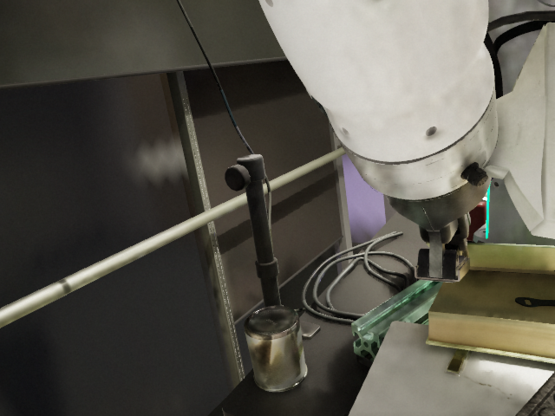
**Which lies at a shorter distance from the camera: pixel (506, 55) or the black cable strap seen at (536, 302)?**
the black cable strap seen at (536, 302)

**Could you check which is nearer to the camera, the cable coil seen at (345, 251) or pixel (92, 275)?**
the cable coil seen at (345, 251)

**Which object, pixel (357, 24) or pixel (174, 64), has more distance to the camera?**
pixel (174, 64)

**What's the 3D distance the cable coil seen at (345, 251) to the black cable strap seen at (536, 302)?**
37cm

